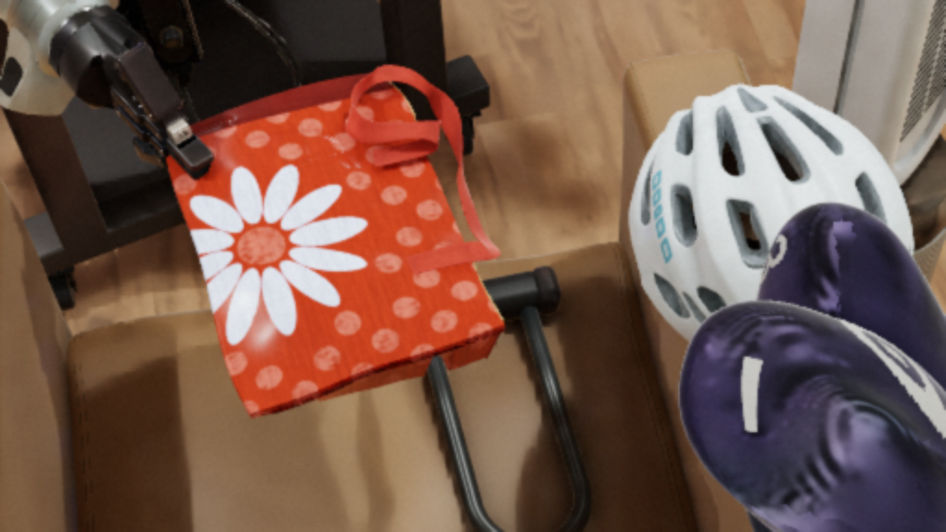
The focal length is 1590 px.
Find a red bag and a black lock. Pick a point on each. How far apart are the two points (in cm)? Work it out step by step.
Red bag: pixel (300, 285), depth ≈ 120.0 cm
Black lock: pixel (520, 290), depth ≈ 149.4 cm
Offset across the image ≈ 17.4 cm
Depth offset = 149.4 - 120.0 = 29.4 cm
Straight-line distance = √(offset across the image² + depth offset²) = √(17.4² + 29.4²) = 34.2 cm
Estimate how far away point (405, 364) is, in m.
1.175
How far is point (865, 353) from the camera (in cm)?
76.7
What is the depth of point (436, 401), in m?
1.446
